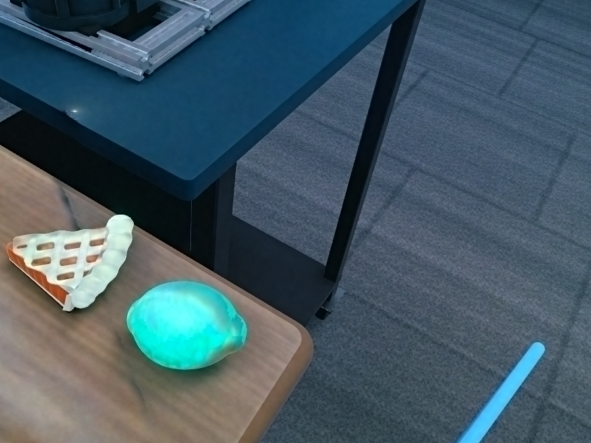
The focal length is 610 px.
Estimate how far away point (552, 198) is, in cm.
165.5
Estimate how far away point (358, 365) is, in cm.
123.0
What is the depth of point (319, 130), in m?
1.74
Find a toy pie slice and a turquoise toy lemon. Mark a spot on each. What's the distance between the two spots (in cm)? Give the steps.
Toy pie slice: pixel (60, 255), depth: about 34.8 cm
Turquoise toy lemon: pixel (167, 331), depth: about 29.7 cm
Offset in the image plane: about 7.8 cm
Depth offset = 34.8 - 29.7 = 5.1 cm
Total distance = sqrt(offset in the image plane^2 + depth offset^2) = sqrt(7.8^2 + 5.1^2) = 9.3 cm
